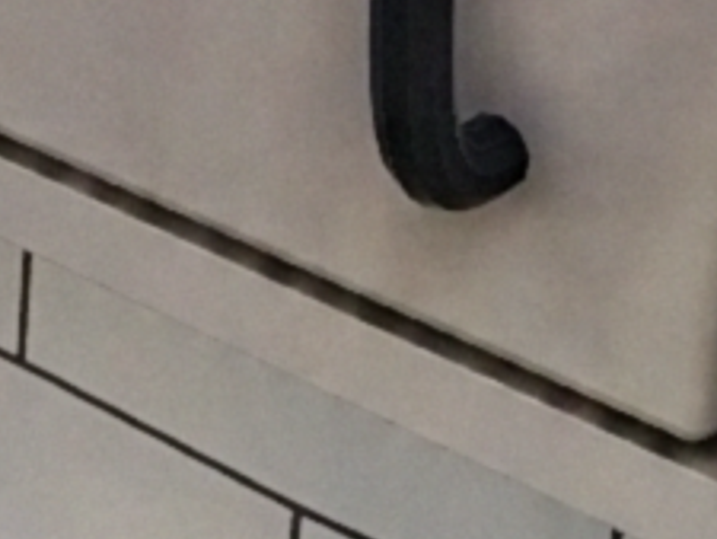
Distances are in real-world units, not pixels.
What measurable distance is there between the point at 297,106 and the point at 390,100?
3.2 centimetres

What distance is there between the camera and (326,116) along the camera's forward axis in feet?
1.062

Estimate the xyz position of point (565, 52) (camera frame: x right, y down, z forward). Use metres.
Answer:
(0.018, -0.019, 0.303)

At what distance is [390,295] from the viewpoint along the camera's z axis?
1.064 ft

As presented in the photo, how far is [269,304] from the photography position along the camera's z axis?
1.100 ft

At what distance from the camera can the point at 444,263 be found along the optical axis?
31.9 cm

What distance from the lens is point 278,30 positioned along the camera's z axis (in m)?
0.325

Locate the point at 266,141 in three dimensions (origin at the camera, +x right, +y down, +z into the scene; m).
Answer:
(-0.009, -0.012, 0.330)

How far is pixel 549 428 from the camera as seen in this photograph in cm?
31.6

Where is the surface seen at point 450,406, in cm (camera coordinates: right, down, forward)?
(0.9, 1.3, 32.3)

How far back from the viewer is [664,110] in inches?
11.71

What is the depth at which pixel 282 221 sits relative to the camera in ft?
1.087

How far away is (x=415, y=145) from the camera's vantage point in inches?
11.69
